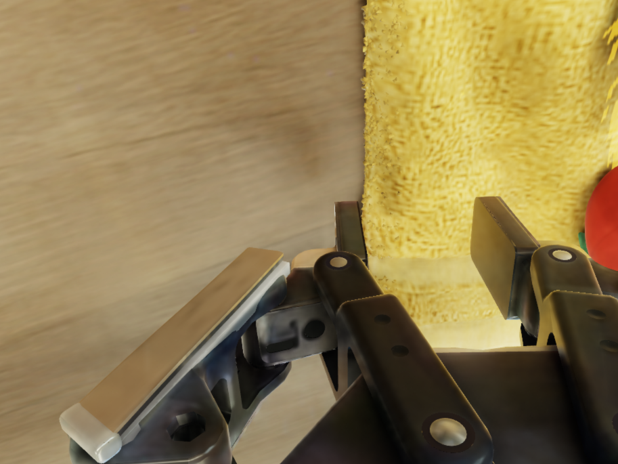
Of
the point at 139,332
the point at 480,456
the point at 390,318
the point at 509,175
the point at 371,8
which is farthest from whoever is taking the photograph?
the point at 139,332

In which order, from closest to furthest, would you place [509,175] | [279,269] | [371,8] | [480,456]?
1. [480,456]
2. [279,269]
3. [371,8]
4. [509,175]

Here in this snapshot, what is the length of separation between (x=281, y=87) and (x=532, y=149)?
8.2cm

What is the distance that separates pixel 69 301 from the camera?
185mm

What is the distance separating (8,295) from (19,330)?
0.61 inches

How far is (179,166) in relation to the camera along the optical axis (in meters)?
0.168

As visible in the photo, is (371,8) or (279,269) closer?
(279,269)

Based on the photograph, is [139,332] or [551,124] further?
[139,332]

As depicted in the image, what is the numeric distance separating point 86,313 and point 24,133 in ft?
0.226

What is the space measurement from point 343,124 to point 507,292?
74 mm

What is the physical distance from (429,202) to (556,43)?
6.0 centimetres

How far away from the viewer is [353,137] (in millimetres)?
176

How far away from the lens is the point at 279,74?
160 mm

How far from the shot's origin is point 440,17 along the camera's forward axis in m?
0.145

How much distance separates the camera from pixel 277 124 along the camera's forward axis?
16.8 cm

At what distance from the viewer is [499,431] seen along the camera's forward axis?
0.260ft

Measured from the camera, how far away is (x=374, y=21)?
0.502 feet

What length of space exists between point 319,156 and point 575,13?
83 millimetres

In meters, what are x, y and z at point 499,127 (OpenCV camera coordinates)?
(0.061, -0.033, 0.167)

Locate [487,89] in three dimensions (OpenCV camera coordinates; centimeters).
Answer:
(5.4, -4.4, 16.0)

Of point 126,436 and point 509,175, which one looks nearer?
point 126,436

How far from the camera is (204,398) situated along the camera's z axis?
8.4cm

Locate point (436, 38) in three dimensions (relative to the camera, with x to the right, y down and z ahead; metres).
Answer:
(0.036, -0.054, 0.147)
